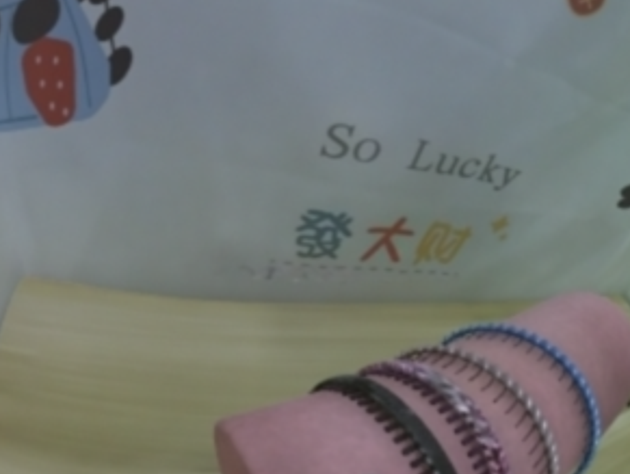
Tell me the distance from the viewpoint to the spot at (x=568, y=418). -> 15.2 centimeters.
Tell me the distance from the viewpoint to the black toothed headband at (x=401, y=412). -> 13.6 centimeters.
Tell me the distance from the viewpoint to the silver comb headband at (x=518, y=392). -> 14.9 centimeters.
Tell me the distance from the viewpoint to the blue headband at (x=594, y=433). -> 15.2 centimeters.
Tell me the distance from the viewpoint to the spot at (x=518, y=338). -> 19.2 centimeters.
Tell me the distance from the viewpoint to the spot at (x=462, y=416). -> 13.8 centimeters.
